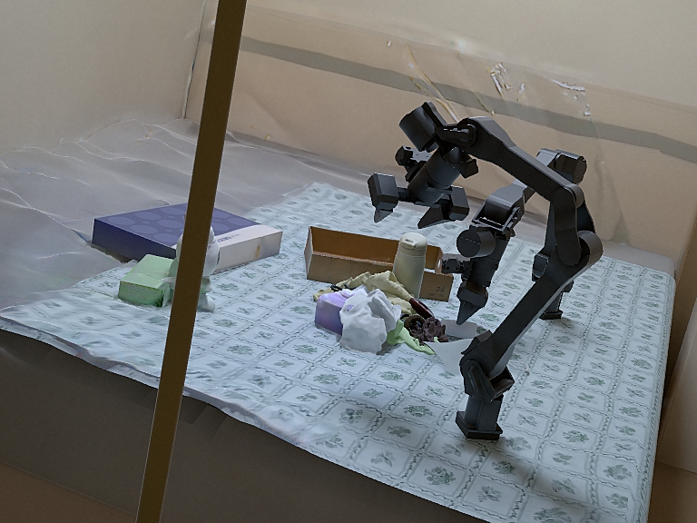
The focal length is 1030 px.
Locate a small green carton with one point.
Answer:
(132, 290)

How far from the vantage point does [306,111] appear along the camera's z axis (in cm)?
365.2

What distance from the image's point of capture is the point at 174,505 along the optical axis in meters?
1.691

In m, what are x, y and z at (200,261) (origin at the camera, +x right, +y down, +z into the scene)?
(-0.118, 0.000, 0.821)

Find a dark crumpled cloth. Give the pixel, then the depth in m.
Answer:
[433, 326], 2.105 m

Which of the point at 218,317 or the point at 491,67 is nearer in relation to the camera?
the point at 218,317

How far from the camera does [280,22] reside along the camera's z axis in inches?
142.61

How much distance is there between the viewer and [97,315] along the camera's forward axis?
190.9 cm

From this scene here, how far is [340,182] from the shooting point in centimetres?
337.8

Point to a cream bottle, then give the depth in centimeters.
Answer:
(408, 271), 221.7 centimeters

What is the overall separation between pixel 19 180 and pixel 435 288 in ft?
3.621

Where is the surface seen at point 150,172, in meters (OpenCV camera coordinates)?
(-0.564, -0.254, 2.939)

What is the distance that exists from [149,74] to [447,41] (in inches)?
40.55

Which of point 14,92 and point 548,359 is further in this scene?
point 14,92

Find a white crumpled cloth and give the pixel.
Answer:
(359,320)

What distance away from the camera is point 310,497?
160.6cm

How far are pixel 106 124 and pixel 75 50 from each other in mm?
332

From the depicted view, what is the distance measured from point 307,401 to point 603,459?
0.514 m

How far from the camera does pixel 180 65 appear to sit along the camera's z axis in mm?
3685

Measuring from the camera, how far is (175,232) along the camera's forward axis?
91.00 inches

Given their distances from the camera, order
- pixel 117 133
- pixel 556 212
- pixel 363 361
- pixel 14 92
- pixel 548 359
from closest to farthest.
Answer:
pixel 556 212, pixel 363 361, pixel 548 359, pixel 14 92, pixel 117 133
